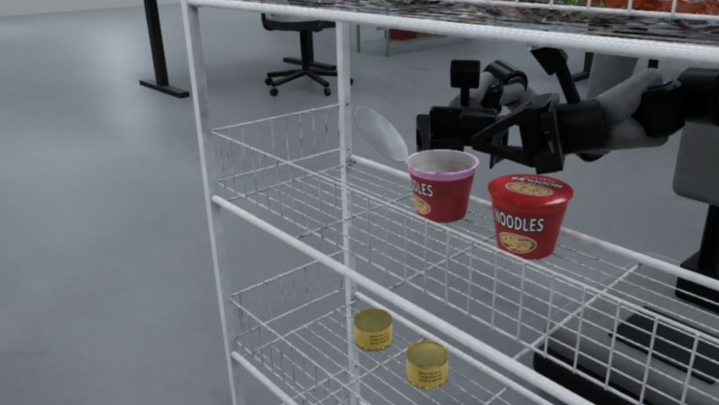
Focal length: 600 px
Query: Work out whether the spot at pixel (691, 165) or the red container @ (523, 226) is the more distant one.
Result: spot at pixel (691, 165)
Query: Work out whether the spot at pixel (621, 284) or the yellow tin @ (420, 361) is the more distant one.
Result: spot at pixel (621, 284)
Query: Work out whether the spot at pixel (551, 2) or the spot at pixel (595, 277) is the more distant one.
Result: spot at pixel (595, 277)
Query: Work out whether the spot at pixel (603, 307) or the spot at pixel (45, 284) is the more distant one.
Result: spot at pixel (45, 284)
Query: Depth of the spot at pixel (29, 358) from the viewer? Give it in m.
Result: 1.5
